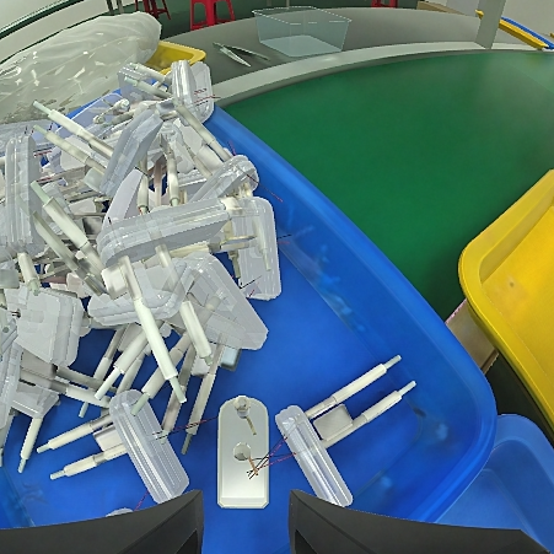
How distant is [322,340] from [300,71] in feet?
1.184

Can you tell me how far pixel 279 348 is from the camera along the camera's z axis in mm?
154

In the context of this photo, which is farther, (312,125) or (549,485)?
(312,125)

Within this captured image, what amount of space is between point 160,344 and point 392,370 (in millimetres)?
110

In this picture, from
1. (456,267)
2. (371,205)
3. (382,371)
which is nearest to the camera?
(382,371)

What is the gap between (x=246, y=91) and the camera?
13.15 inches

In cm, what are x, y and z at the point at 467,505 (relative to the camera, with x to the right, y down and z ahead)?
(10.6, 11.8, 12.5)

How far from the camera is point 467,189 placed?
27.6 centimetres

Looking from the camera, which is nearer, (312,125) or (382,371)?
(382,371)

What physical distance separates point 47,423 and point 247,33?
614 millimetres

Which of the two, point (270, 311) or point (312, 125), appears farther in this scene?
point (312, 125)

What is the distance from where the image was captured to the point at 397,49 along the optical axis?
45.7 cm

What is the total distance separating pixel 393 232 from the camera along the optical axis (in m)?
0.240

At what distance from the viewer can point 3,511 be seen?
0.088 meters

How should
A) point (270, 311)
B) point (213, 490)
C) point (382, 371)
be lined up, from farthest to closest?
point (270, 311) → point (382, 371) → point (213, 490)

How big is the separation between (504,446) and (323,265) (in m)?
0.133

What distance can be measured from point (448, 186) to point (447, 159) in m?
0.048

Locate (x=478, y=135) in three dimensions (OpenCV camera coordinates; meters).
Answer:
(0.256, -0.180, 0.337)

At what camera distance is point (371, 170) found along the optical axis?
0.915 ft

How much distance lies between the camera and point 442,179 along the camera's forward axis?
280mm

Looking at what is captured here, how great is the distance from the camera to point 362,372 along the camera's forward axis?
15.2 centimetres

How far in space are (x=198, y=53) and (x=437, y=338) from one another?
0.384 m

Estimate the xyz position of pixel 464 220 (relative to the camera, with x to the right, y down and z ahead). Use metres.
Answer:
(0.164, -0.051, 0.253)
